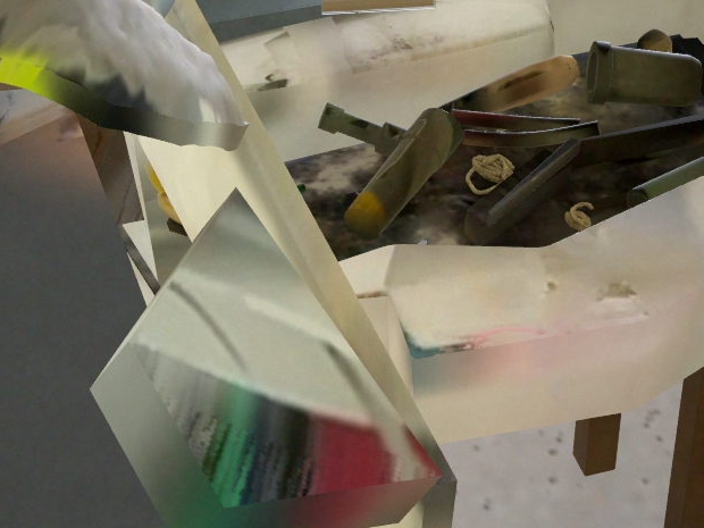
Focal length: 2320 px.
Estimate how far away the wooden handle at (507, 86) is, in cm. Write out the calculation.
Real span ≈ 2.9 cm
Opposite edges: (503, 76), (516, 106)
Span in pixels = √((516 − 503)² + (106 − 76)²) = 33 px
Depth = focal length × real span / span in pixels = 2320 × 2.9 / 33 = 203.9 cm
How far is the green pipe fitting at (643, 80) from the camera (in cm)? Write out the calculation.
Real span ≈ 4.7 cm
Opposite edges: (641, 104), (646, 50)
Span in pixels = √((646 − 641)² + (104 − 50)²) = 54 px
Depth = focal length × real span / span in pixels = 2320 × 4.7 / 54 = 201.9 cm
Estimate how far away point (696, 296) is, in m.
1.77
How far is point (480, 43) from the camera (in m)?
2.02
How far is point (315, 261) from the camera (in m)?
1.17
